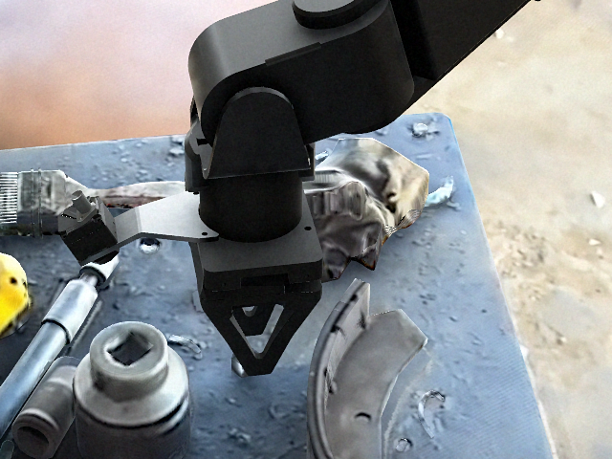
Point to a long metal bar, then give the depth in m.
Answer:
[61, 331], 1.037 m

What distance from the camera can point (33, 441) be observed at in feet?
3.245

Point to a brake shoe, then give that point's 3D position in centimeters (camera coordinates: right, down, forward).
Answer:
[384, 345], at (4.5, 6.7, 99.9)

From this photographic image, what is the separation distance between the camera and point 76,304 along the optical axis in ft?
3.451

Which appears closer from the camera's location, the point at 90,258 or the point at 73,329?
the point at 90,258

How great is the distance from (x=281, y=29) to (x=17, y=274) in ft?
0.819

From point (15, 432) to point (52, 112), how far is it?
72.8cm

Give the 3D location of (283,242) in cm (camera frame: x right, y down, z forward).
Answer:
(-1.2, 0.7, 94.5)

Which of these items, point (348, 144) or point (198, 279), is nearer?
point (198, 279)

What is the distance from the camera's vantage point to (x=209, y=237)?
944 mm

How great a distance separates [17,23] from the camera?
5.666ft

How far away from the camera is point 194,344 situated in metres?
1.053

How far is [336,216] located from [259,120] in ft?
0.729

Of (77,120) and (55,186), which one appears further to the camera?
(77,120)

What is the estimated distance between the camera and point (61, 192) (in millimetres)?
1137

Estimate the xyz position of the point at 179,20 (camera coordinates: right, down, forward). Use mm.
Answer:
(-129, -212, 1767)

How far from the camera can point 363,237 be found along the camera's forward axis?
1097 millimetres

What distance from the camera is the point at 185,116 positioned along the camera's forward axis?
166.3cm

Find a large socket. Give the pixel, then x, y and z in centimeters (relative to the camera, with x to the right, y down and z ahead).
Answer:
[143, 381], at (-8.8, 8.2, 94.0)

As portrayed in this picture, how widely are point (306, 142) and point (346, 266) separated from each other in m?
0.207
